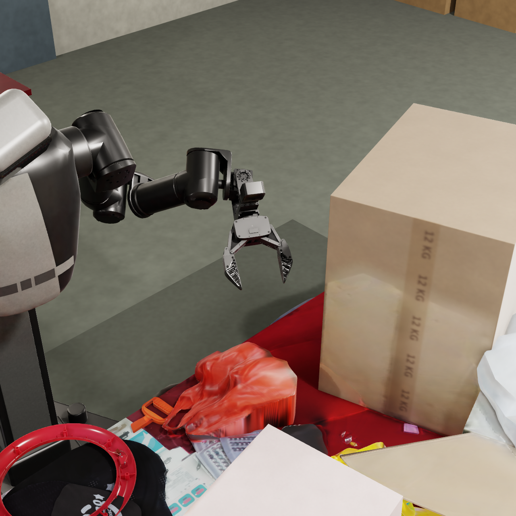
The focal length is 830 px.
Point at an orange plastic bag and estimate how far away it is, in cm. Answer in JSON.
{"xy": [219, 408], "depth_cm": 177.5}
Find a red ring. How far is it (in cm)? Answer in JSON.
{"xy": [85, 431], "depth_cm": 178.2}
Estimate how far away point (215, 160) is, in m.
1.869
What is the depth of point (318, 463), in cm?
134.9
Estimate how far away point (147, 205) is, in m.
1.932
